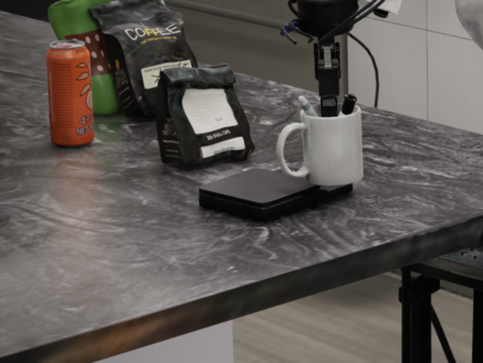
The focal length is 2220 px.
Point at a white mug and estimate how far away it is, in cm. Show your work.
Pixel: (328, 135)
Edges: (276, 146), (361, 143)
Size in pixels = √((361 − 276)² + (146 − 143)²) = 85 px
Real size ≈ 11.6 cm
Depth = focal length × real size / size in pixels = 2220 × 11.6 / 85 = 303.0 cm
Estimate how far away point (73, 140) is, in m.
3.35
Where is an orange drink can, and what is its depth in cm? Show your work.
Pixel: (75, 126)
Edges: (66, 40), (72, 148)
Size in pixels = √((72 − 66)² + (148 − 40)²) = 108 px
Real size ≈ 16.5 cm
Depth = focal length × real size / size in pixels = 2220 × 16.5 / 108 = 339.2 cm
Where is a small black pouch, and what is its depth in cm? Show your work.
Pixel: (193, 130)
Edges: (198, 67), (208, 164)
Size in pixels = √((208 − 198)² + (164 − 67)²) = 98 px
Real size ≈ 14.3 cm
Depth = focal length × real size / size in pixels = 2220 × 14.3 / 98 = 323.9 cm
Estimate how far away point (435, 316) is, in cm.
396.1
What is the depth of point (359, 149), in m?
3.00
